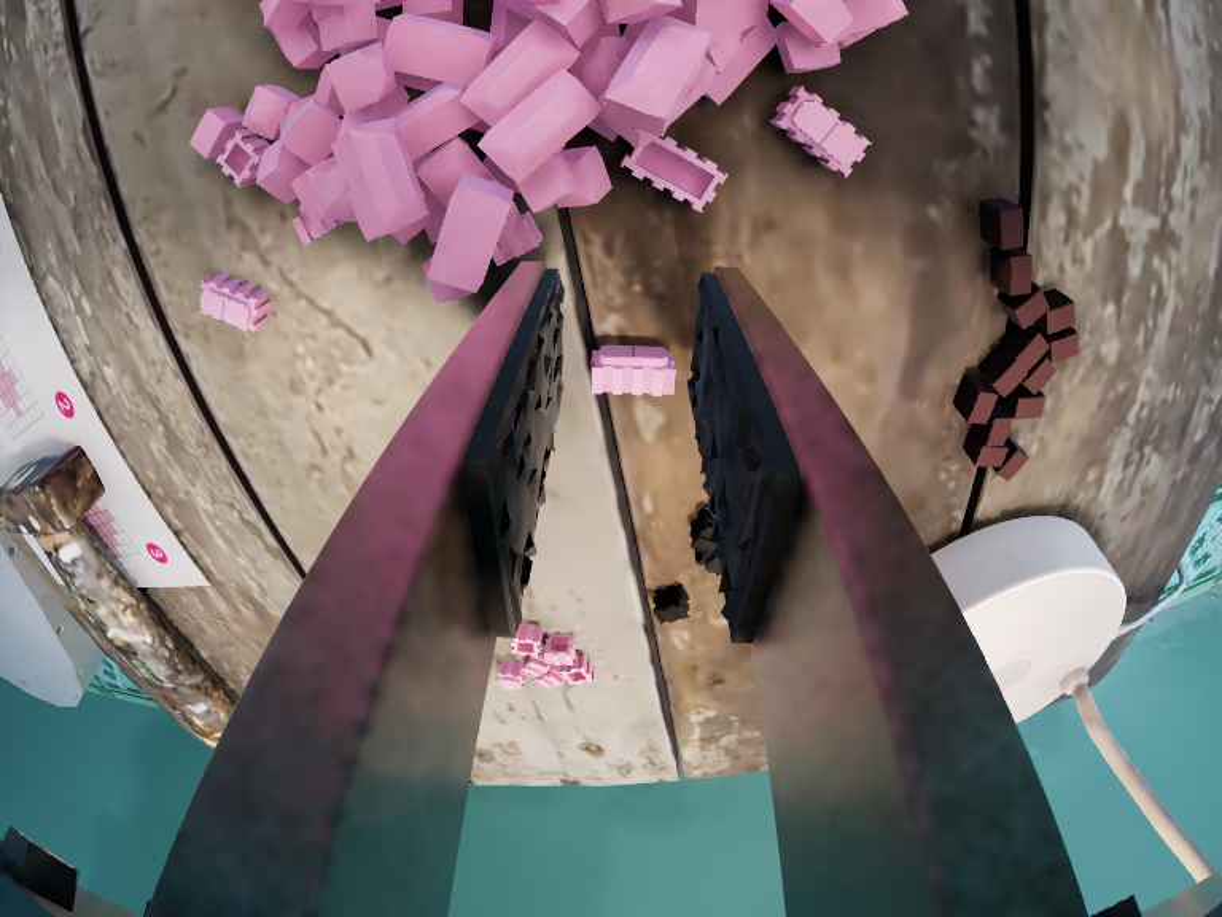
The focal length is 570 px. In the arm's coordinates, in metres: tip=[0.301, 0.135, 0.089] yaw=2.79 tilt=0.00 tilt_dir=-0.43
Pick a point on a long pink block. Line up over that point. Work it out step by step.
Long pink block: pixel (832, 136)
Going straight down, the gripper lands at: (628, 304)
Gap right in the picture ≈ 0.031 m
Gap up in the picture ≈ 0.034 m
Picture right, in the arm's axes = (cos(yaw), sin(yaw)) = (cos(2.79), sin(2.79)) = (-0.939, 0.344)
Picture up, in the arm's axes = (-sin(yaw), cos(yaw)) = (-0.344, -0.939)
Move = gap right × picture right + gap up × picture up = 0.031 × (-0.939, 0.344) + 0.034 × (-0.344, -0.939) = (-0.041, -0.021) m
Target = tip + move = (0.301, 0.135) + (-0.041, -0.021) = (0.260, 0.114) m
Distance to move = √((-0.041)² + (-0.021)²) = 0.046 m
Lined up already (within 0.02 m)? 0.046 ≥ 0.02, so no
